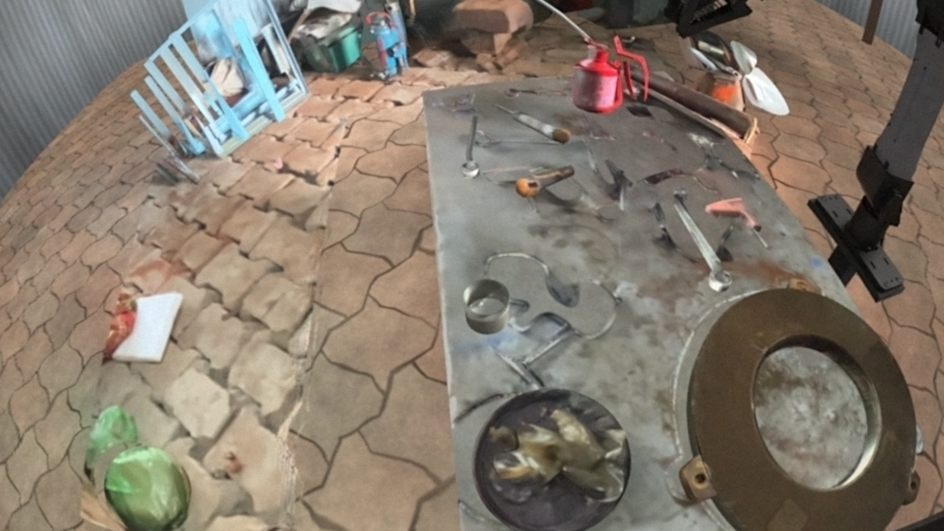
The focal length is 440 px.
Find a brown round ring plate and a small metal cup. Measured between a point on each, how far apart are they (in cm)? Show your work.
Brown round ring plate: pixel (713, 415), depth ~ 34.4 cm
Small metal cup: pixel (481, 316), depth ~ 44.8 cm
Gap in the image plane ~ 23.8 cm
Depth gap = 44.8 - 34.4 = 10.4 cm
Distance = sqrt(gap in the image plane**2 + depth gap**2) = sqrt(23.8**2 + 10.4**2) = 26.0 cm
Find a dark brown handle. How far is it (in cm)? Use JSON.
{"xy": [719, 112], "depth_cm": 68.1}
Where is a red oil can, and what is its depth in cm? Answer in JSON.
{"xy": [602, 76], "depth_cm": 71.6}
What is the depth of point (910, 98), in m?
0.29
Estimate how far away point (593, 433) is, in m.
0.34
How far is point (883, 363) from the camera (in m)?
0.32
